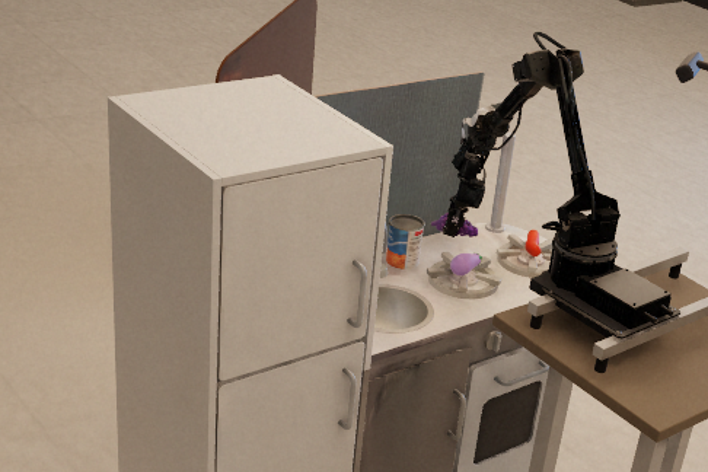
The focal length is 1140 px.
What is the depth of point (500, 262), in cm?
217.2
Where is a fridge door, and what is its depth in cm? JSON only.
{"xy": [273, 431], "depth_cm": 175.4}
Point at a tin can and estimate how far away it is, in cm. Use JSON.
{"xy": [410, 248], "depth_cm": 208.6}
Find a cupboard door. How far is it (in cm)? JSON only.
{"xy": [431, 399], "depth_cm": 199.0}
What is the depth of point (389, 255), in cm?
210.5
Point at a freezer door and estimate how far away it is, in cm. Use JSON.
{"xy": [283, 295], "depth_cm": 163.5}
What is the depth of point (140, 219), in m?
1.67
